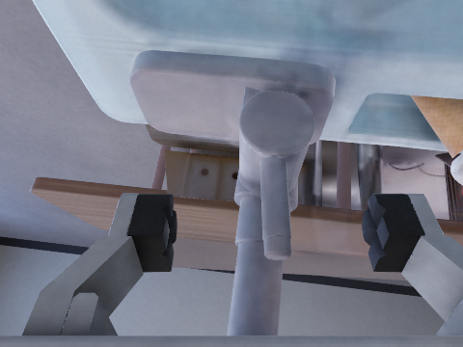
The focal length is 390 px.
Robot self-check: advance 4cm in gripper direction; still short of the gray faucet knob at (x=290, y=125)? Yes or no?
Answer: no
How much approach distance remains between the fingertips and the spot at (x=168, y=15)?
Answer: About 8cm along the axis.
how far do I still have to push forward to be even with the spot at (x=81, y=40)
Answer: The spot at (x=81, y=40): 7cm.
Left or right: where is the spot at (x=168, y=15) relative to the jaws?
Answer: My answer: left.
